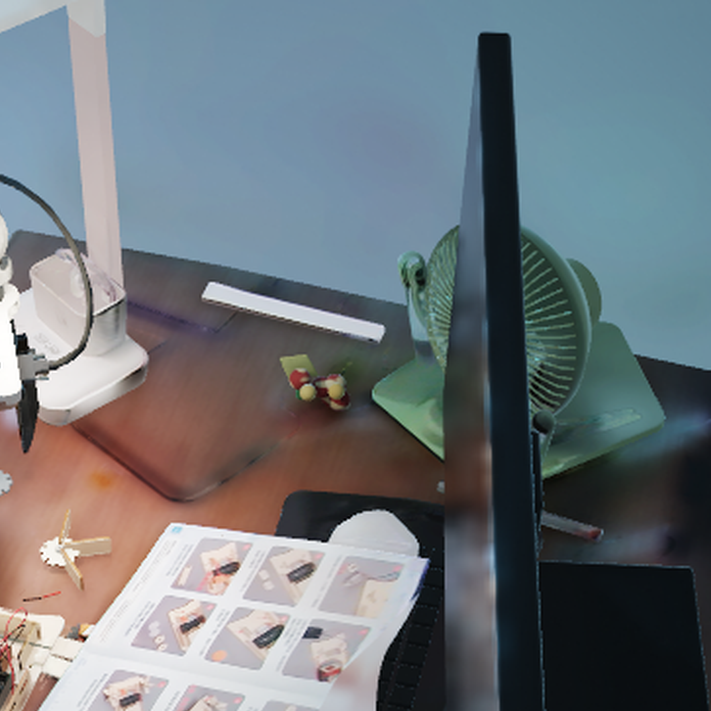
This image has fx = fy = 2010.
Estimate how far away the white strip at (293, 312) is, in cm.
171.5
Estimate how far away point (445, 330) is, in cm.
156.2
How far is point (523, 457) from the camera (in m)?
0.982
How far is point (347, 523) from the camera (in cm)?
145.7
